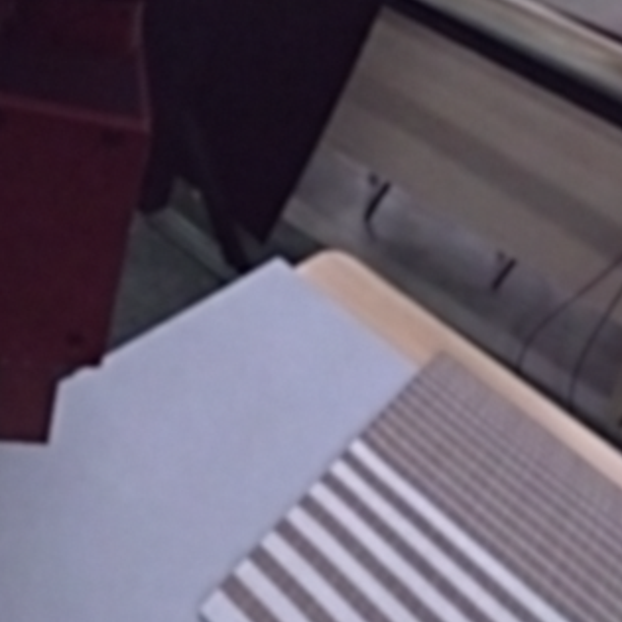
Point (58, 193) — depth in cm? Tell me briefly.
Answer: 14.7 centimeters from the camera.
Point (164, 613) or point (245, 0), farther from camera? Tell me briefly.
Answer: Point (245, 0) sits farther back.
how far away is point (14, 48) from the camera in this shot
Answer in cm. Tell me briefly.
Answer: Its depth is about 16.2 centimeters.
Tell me the distance from the camera to point (363, 380). Answer in cm. Tell me briefly.
Answer: I'd estimate 47.9 centimeters.
